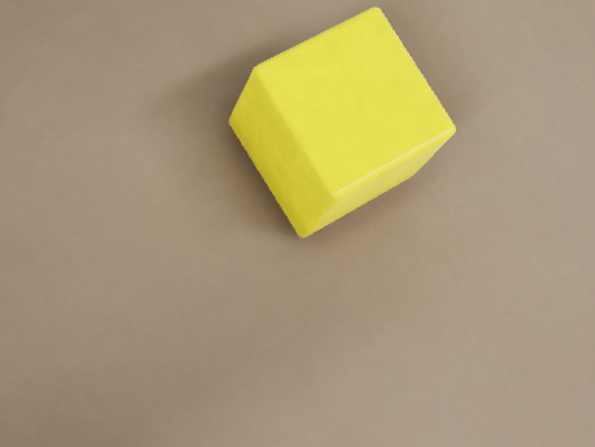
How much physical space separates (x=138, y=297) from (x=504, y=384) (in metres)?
0.130

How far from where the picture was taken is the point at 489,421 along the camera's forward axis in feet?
1.426

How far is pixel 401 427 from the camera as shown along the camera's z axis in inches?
16.82

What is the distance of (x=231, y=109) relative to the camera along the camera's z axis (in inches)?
17.51

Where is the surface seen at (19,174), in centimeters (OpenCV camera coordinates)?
(-9.2, -1.6, 42.2)

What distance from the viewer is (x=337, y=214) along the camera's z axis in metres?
0.427

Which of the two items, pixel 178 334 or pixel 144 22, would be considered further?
pixel 144 22

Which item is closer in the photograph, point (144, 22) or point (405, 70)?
point (405, 70)

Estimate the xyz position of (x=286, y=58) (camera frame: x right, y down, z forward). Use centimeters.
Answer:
(-0.3, -5.2, 39.9)

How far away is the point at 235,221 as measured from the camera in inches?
17.09

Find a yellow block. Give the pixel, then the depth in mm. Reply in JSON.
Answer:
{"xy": [354, 79], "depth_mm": 403}

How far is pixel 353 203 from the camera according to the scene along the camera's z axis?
42.4 cm

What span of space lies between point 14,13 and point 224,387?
14.6 cm

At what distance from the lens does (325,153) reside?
15.50 inches

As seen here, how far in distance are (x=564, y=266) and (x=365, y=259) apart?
0.076 metres

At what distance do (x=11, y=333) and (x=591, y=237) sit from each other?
0.209 meters

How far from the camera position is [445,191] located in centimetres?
45.4
